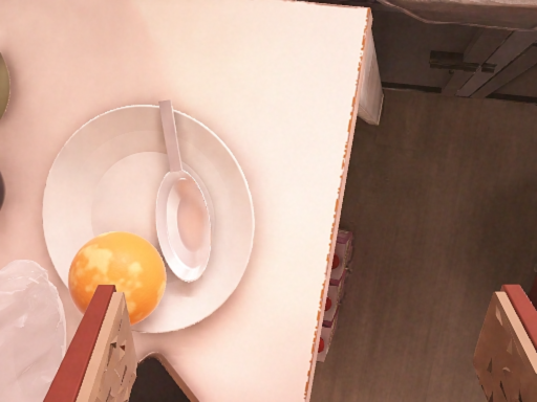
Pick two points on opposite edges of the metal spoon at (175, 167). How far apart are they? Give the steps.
Actual span ≈ 15.0 cm
Edges: (167, 99), (190, 281)
Apparent span = √((190 − 167)² + (281 − 99)²) = 183 px
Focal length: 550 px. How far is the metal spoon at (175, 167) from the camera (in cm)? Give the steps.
Depth = focal length × actual span / apparent span = 550 × 15.0 / 183 = 45.1 cm
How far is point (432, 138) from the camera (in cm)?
121.3
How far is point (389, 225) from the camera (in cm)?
125.0
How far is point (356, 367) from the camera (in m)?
1.30
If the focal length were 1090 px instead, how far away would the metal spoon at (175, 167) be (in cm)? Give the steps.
Depth = focal length × actual span / apparent span = 1090 × 15.0 / 183 = 89.3 cm
